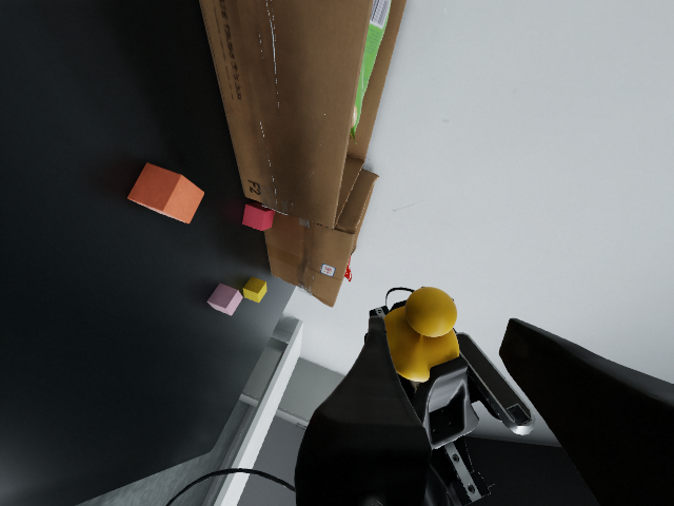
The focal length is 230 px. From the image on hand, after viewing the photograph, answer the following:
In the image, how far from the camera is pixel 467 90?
35.0 centimetres

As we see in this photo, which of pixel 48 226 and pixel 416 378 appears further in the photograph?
pixel 48 226

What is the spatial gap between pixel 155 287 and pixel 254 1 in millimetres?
282

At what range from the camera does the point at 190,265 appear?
303mm

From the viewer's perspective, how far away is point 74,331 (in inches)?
7.64

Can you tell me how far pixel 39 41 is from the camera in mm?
125

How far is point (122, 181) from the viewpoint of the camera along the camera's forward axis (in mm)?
190

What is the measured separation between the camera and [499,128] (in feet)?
1.222

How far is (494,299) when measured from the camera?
27.33 inches

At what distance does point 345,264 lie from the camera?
446mm

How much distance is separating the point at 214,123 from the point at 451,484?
0.375 meters

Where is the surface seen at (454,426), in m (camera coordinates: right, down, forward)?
(0.080, 0.118, 0.159)

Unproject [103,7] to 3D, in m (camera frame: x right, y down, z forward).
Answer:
(-0.144, -0.152, 0.145)

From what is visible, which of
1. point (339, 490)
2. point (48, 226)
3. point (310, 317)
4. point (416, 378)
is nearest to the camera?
point (339, 490)

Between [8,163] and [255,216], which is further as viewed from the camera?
[255,216]

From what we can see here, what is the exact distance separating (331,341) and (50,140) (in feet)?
5.118

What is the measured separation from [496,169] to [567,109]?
4.37 inches

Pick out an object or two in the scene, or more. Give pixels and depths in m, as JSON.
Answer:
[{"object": "yellow block", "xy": [253, 287], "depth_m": 0.487}, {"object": "orange cube", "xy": [156, 188], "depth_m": 0.198}, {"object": "light pink cube", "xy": [229, 299], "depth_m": 0.375}, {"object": "yellow rubber duck", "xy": [428, 309], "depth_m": 0.125}]
